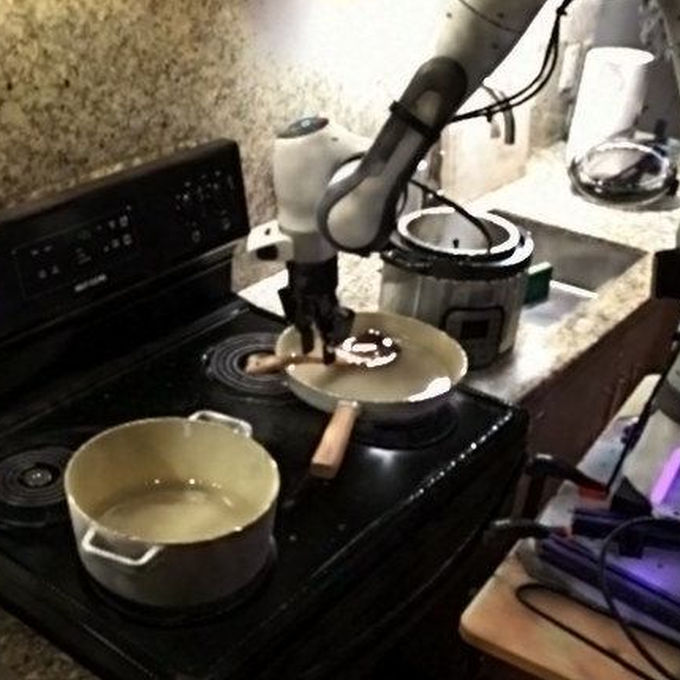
what depth is pixel (x=615, y=67) at
Use cm.
Answer: 261 cm
The pot at (x=135, y=494) and the pressure cooker lid at (x=630, y=165): which of them is farther from the lens?
Answer: The pressure cooker lid
What's the depth to pixel (x=582, y=43) in cm?
Answer: 296 cm
Is the pan at (x=411, y=377) nearer than 300 cm to the camera or not? Answer yes or no.
Answer: Yes
Is pixel (x=49, y=32) located more distant from the camera compared to pixel (x=294, y=671)? Answer yes or no.
Answer: Yes
I want the one farther from the camera, pixel (x=318, y=565) or pixel (x=562, y=355).
Answer: Pixel (x=562, y=355)
So how far away from us is pixel (x=595, y=399) in this picture in cm?
Answer: 214 cm
